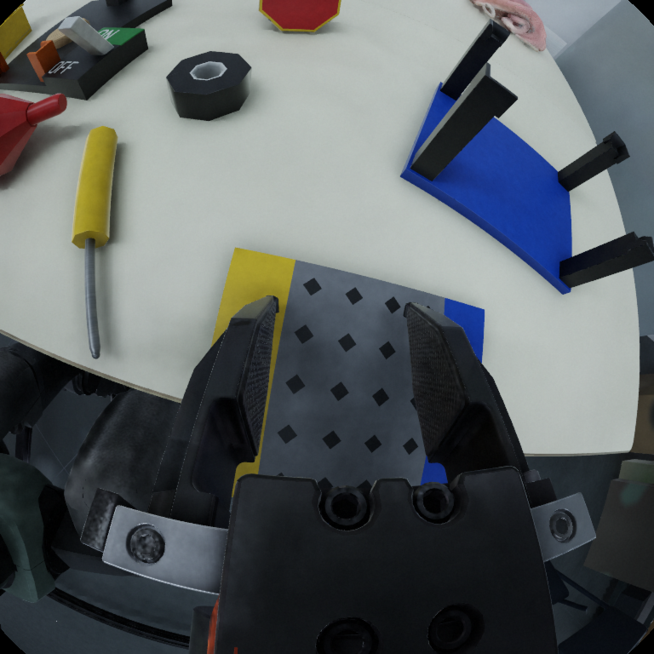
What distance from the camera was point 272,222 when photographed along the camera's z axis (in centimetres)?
13.1

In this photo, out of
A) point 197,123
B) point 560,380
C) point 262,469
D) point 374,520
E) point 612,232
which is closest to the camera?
point 374,520

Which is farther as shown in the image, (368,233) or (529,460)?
(529,460)

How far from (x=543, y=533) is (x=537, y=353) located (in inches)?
6.28

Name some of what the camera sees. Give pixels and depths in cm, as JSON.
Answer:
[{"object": "pink towel", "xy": [536, 49], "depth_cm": 28.0}, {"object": "weight", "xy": [220, 95], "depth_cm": 11.8}, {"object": "blue stand", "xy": [519, 192], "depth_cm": 16.4}]

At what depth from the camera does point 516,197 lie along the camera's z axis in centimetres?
16.2

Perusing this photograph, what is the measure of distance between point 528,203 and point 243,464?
22.4cm

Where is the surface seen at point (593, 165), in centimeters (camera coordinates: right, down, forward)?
(20.3, -12.3, 14.8)

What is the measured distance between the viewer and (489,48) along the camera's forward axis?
0.116 meters

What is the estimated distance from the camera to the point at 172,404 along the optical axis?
0.285 meters

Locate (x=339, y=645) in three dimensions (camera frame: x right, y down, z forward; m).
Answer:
(0.001, 0.030, 0.018)

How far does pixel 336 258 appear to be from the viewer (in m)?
0.135

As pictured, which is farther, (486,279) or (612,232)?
(612,232)

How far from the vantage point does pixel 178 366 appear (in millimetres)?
113

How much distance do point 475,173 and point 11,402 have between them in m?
0.492

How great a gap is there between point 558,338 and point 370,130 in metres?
0.177

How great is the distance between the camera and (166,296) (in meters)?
0.116

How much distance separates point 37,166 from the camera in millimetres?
105
